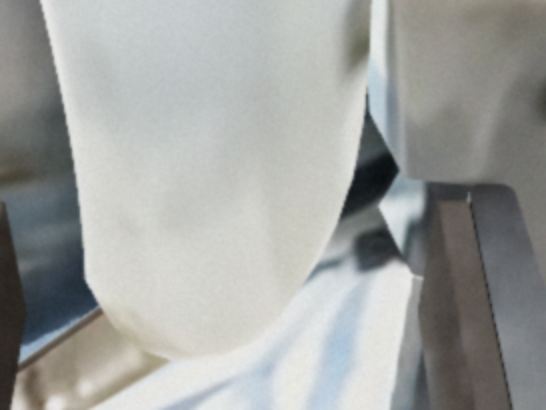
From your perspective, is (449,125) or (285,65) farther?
(449,125)

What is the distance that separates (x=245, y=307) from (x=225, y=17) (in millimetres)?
37

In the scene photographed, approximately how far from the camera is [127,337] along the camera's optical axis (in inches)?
5.07

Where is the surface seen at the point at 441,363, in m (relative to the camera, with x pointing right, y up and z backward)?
(0.016, -0.015, -0.110)

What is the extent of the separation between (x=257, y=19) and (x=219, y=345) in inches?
1.76

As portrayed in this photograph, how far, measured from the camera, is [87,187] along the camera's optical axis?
4.51 inches

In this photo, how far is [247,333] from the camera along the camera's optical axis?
0.124 m

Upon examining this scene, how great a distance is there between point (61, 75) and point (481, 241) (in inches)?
1.64

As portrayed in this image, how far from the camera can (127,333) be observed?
12.7cm

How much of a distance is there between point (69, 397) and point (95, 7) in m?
0.055

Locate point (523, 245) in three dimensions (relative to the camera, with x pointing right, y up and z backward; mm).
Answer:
(23, -4, -107)

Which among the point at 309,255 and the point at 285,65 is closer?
the point at 285,65

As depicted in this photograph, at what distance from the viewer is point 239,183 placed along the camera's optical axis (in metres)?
0.104

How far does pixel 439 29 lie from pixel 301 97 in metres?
0.022

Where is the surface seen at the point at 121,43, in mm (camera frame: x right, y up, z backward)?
(-13, 13, -95)

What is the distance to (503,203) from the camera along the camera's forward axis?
0.110 meters

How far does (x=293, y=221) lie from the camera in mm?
110

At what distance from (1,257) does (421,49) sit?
0.149 feet

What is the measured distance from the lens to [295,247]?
0.113m

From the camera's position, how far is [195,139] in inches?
3.94

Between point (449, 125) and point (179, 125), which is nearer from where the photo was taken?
point (179, 125)
